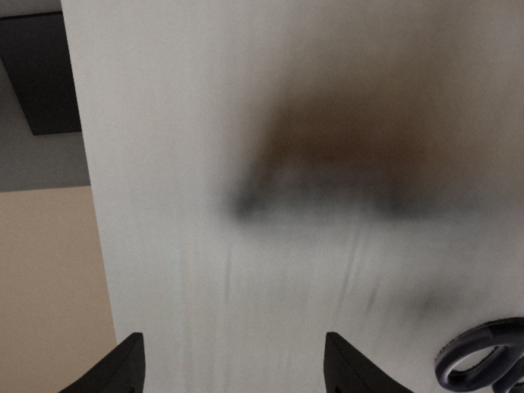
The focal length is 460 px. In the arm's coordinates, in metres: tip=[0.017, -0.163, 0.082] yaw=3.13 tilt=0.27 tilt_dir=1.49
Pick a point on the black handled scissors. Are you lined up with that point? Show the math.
Black handled scissors: pixel (509, 356)
Where the gripper would land: (236, 225)
Offset right in the image ~ 0.125 m
Offset up in the image ~ -0.070 m
Image right, in the arm's axes = (cos(yaw), sin(yaw)) = (cos(3.13), sin(3.13)) = (-1.000, 0.012)
Image up, in the arm's axes = (-sin(yaw), cos(yaw)) = (-0.012, -1.000)
Move = offset right * image right + offset up * image up = 0.125 * (-1.000, 0.012) + (-0.070) * (-0.012, -1.000) = (-0.124, 0.072) m
Target = tip + move = (0.017, -0.163) + (-0.124, 0.072) = (-0.107, -0.091) m
Length of the move = sqrt((-0.124)**2 + 0.072**2) = 0.143 m
Lined up (within 0.02 m)? 0.143 >= 0.02, so no
